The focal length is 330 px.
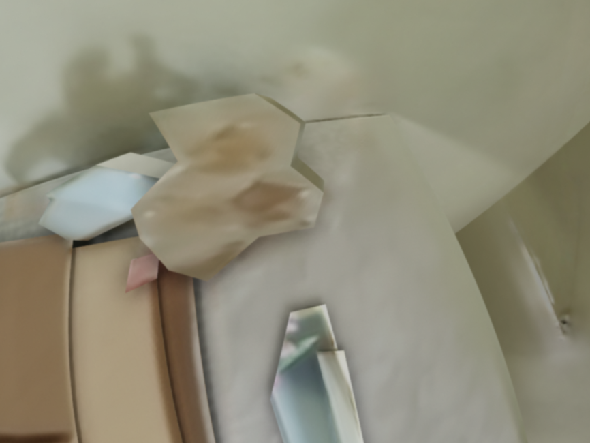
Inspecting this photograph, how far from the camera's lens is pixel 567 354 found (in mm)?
600

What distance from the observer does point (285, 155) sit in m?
0.12

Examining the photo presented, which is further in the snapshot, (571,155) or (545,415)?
(545,415)

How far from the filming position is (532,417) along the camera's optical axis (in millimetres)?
705

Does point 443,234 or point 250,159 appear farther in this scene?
point 443,234

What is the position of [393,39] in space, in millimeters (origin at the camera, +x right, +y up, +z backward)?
(59, 110, -171)

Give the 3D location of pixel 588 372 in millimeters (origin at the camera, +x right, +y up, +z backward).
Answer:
(758, -374, -532)

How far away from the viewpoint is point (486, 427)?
0.459 feet

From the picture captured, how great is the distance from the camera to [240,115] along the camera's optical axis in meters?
0.10

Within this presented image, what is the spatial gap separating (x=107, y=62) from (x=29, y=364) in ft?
0.45

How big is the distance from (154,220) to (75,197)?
0.04 meters

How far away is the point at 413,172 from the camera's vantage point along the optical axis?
0.21 metres

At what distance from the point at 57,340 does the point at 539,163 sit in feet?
2.81

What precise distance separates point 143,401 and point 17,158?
0.470ft

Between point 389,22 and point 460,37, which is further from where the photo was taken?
point 460,37

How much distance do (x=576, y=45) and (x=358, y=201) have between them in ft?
1.03

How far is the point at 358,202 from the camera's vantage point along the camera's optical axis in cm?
19.1

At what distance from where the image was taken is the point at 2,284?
0.354ft

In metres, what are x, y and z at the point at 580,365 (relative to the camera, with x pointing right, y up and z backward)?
(0.744, -0.361, -0.560)

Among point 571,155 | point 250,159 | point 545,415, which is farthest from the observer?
point 545,415

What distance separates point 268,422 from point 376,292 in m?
0.09

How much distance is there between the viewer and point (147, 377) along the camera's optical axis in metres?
0.11

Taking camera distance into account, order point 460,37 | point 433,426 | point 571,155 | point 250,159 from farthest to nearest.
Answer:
point 571,155 > point 460,37 > point 433,426 > point 250,159
